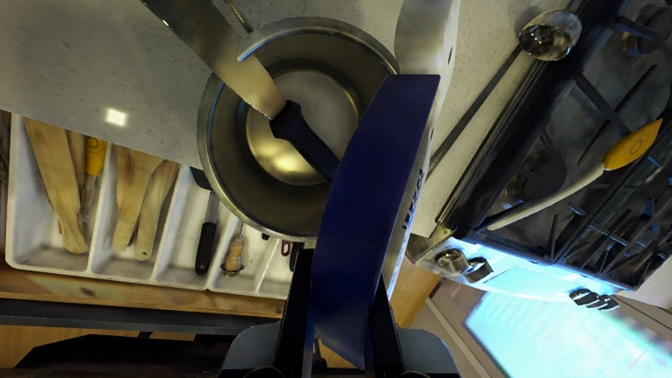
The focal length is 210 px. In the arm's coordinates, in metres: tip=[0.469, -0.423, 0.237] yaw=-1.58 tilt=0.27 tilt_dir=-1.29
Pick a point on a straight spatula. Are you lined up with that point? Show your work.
Straight spatula: at (218, 55)
Spot straight below the gripper: (295, 153)
Gap right in the picture ~ -0.048 m
Gap up in the picture ~ 0.085 m
Picture right, in the arm's axes = (cos(yaw), sin(yaw)) = (cos(-1.58), sin(-1.58)) = (-0.009, -1.000)
Picture up, in the arm's axes = (-sin(yaw), cos(yaw)) = (1.000, -0.009)
Move = gap right * picture right + gap up * picture up = -0.048 * (-0.009, -1.000) + 0.085 * (1.000, -0.009) = (0.085, 0.047) m
New position = tip + move = (0.469, -0.423) + (0.085, 0.047) = (0.554, -0.376) m
Length of the move = sqrt(0.085**2 + 0.047**2) = 0.097 m
Lined up (within 0.02 m)? 0.097 >= 0.02, so no
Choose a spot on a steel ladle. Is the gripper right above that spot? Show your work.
Steel ladle: at (557, 43)
Spot straight below the gripper: (295, 153)
Gap right in the picture ~ 0.340 m
Gap up in the picture ~ 0.129 m
Picture right, in the arm's axes = (cos(yaw), sin(yaw)) = (cos(-1.58), sin(-1.58)) = (-0.009, -1.000)
Picture up, in the arm's axes = (-sin(yaw), cos(yaw)) = (1.000, -0.009)
Move = gap right * picture right + gap up * picture up = 0.340 * (-0.009, -1.000) + 0.129 * (1.000, -0.009) = (0.126, -0.341) m
New position = tip + move = (0.469, -0.423) + (0.126, -0.341) = (0.595, -0.764) m
Length of the move = sqrt(0.126**2 + (-0.341)**2) = 0.364 m
Lined up (within 0.02 m)? 0.364 >= 0.02, so no
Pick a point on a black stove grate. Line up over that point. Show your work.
Black stove grate: at (521, 140)
Spot straight below the gripper: (295, 153)
Gap right in the picture ~ 0.307 m
Gap up in the picture ~ 0.010 m
Picture right, in the arm's axes = (cos(yaw), sin(yaw)) = (cos(-1.58), sin(-1.58)) = (-0.009, -1.000)
Picture up, in the arm's axes = (-sin(yaw), cos(yaw)) = (1.000, -0.009)
Move = gap right * picture right + gap up * picture up = 0.307 * (-0.009, -1.000) + 0.010 * (1.000, -0.009) = (0.007, -0.307) m
New position = tip + move = (0.469, -0.423) + (0.007, -0.307) = (0.476, -0.730) m
Length of the move = sqrt(0.007**2 + (-0.307)**2) = 0.307 m
Lined up to begin with (within 0.02 m)? 0.307 >= 0.02, so no
